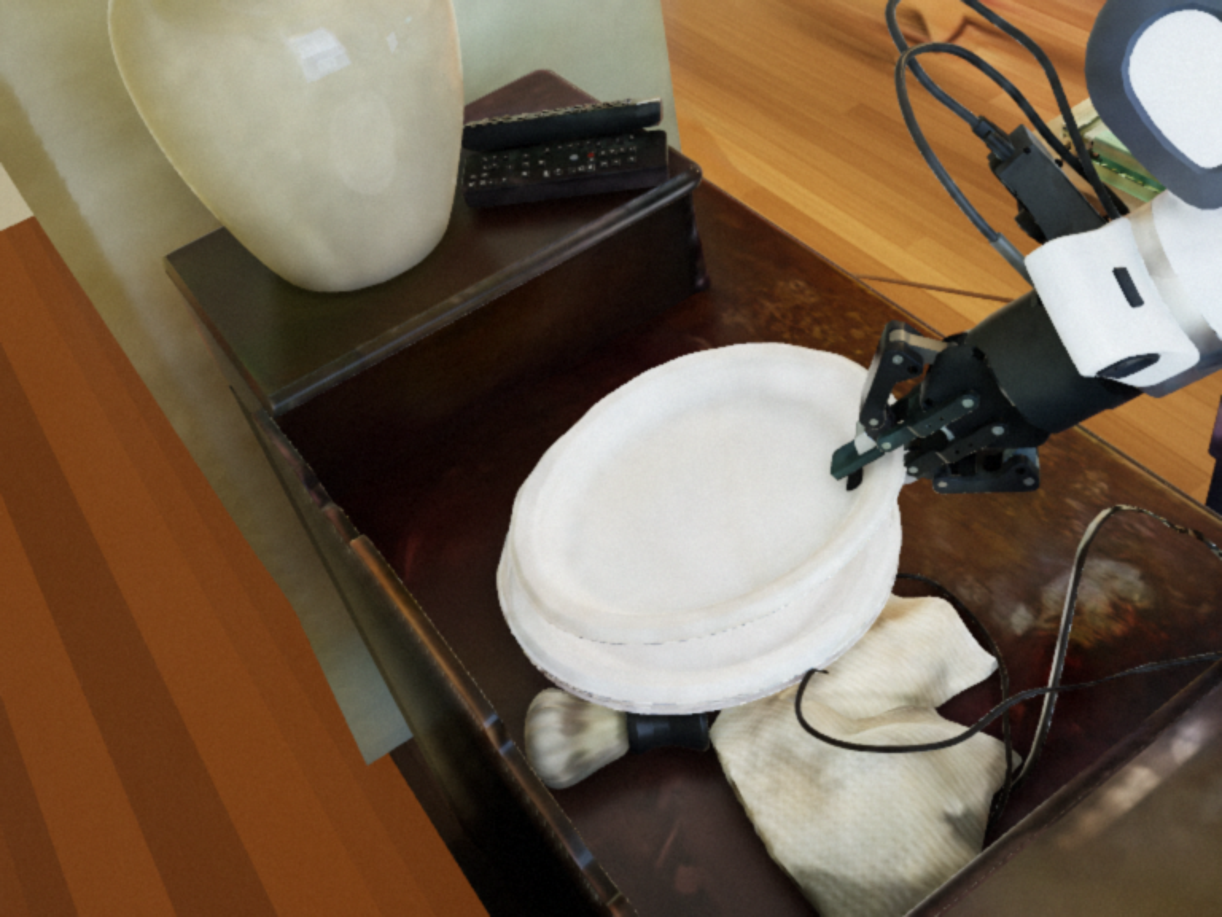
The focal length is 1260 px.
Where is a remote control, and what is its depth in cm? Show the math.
Pixel: (576, 167)
Edges: (461, 183), (668, 156)
Size in the image = sqrt((668 - 461)^2 + (183 - 156)^2) = 209 px
True size ≈ 15.9 cm
Depth = focal length * true size / size in the image = 1260 * 15.9 / 209 = 95.9 cm
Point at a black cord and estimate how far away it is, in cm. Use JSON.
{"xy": [1041, 736], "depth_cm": 69.4}
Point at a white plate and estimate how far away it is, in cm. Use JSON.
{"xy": [692, 472], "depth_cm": 81.3}
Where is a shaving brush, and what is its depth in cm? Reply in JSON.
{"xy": [581, 728], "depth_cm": 73.5}
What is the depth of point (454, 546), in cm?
89.8
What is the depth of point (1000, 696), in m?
0.75
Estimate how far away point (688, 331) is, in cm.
101.5
